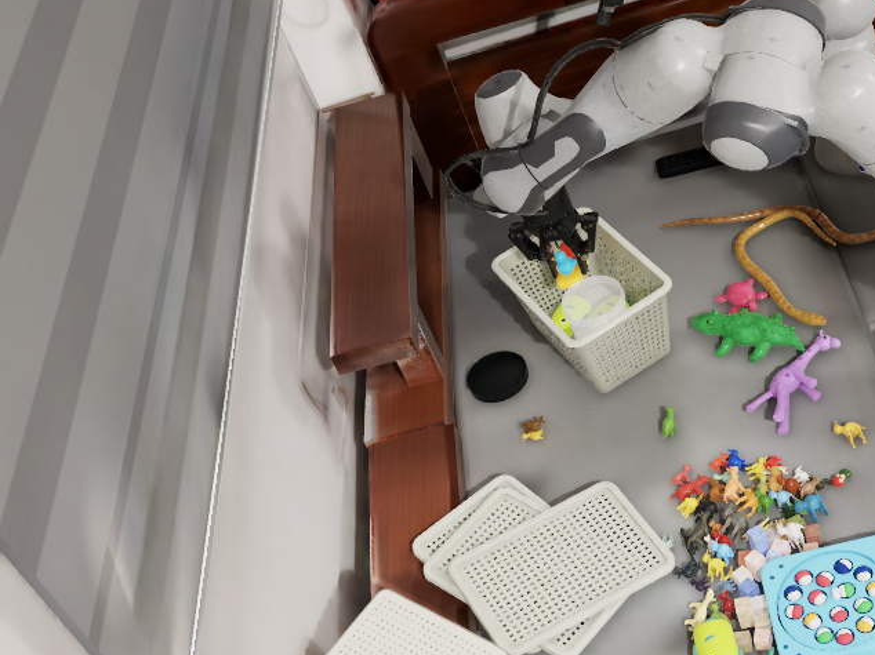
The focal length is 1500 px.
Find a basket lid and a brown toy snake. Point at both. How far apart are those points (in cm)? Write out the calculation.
Basket lid: at (545, 635), depth: about 190.7 cm
Brown toy snake: at (730, 218), depth: about 241.4 cm
Offset across the image: about 63.9 cm
Depth offset = 241.4 - 190.7 = 50.7 cm
Distance = sqrt(offset across the image^2 + depth offset^2) = sqrt(63.9^2 + 50.7^2) = 81.6 cm
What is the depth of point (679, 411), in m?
2.17
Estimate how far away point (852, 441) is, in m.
2.04
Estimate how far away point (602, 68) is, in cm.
181.7
